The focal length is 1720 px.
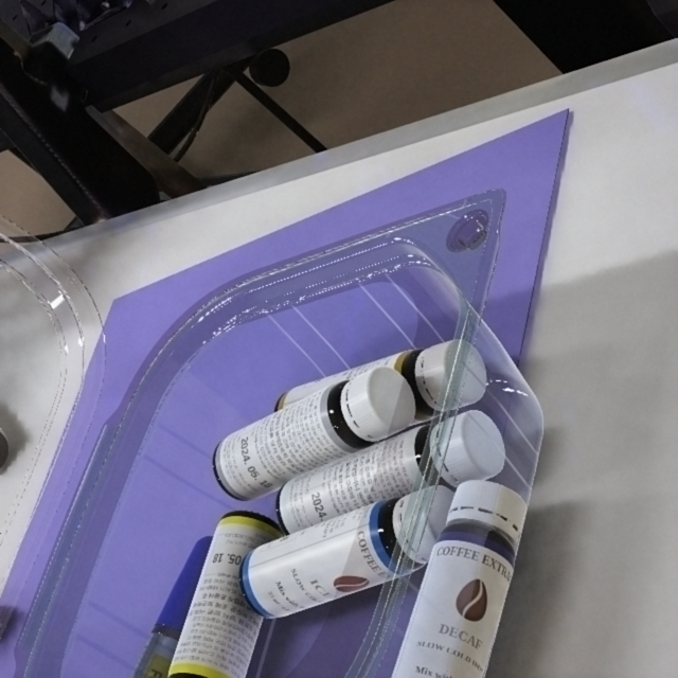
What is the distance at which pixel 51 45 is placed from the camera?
34.60 inches

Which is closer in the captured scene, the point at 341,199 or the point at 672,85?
the point at 672,85

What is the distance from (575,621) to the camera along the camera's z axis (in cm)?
47.2

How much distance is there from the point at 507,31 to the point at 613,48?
3.855 ft

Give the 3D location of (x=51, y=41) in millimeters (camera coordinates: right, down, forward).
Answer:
(-147, -152, 879)

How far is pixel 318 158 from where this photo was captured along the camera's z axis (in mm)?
746

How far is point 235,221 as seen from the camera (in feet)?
2.454

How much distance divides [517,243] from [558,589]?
148 millimetres

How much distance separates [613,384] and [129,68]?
0.419 m

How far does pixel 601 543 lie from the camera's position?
0.482 meters

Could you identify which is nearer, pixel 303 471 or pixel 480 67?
pixel 303 471

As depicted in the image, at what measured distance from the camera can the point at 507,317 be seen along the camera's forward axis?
56.9 cm

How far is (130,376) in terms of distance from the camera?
72.9 cm

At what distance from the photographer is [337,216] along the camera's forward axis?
0.685 metres

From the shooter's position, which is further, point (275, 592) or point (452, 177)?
point (452, 177)

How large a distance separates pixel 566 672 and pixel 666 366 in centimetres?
9.8

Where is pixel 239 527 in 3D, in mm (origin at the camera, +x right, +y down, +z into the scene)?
(-32, 61, 561)

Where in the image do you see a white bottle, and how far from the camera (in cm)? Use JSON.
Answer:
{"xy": [485, 623], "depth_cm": 47.1}
